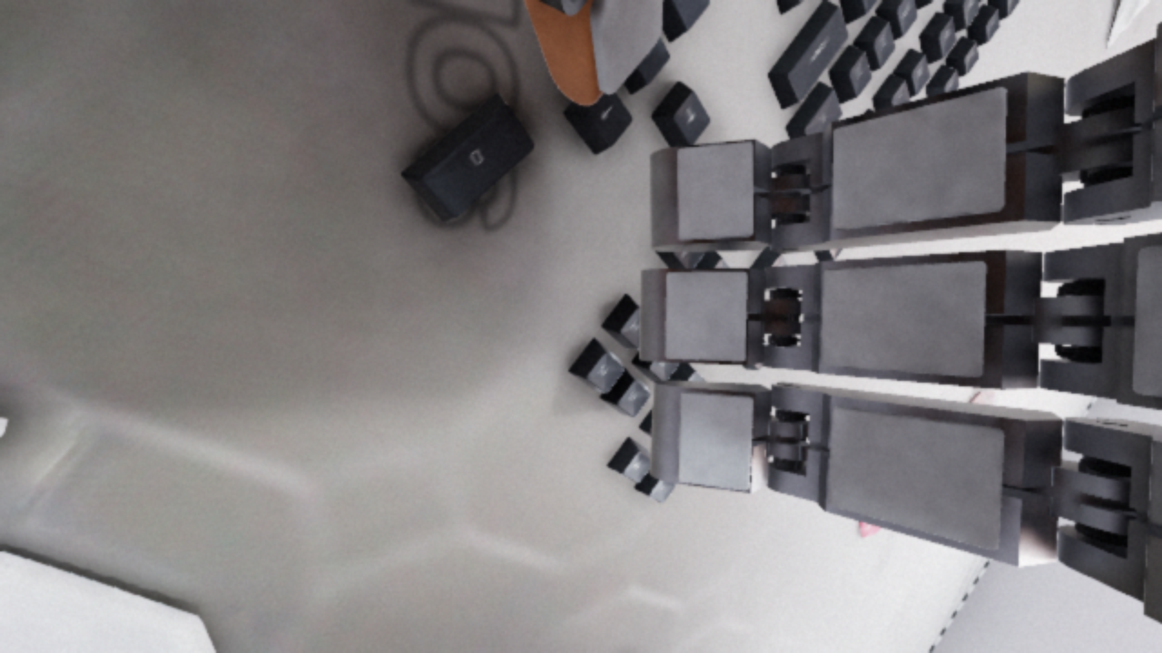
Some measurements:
**Question:** What's the end-to-end length of the zero keycap at <449, 164>? Report lengths in centimeters. Answer in a sentence.
**Answer:** End to end, the zero keycap at <449, 164> spans about 3.5 centimeters.

**Question:** Which sits closer to the camera, the keycap at <816, 51> or the zero keycap at <449, 164>, in this frame? Answer in a sentence.
**Answer:** Of the zero keycap at <449, 164> and the keycap at <816, 51>, the one nearer the lens is the zero keycap.

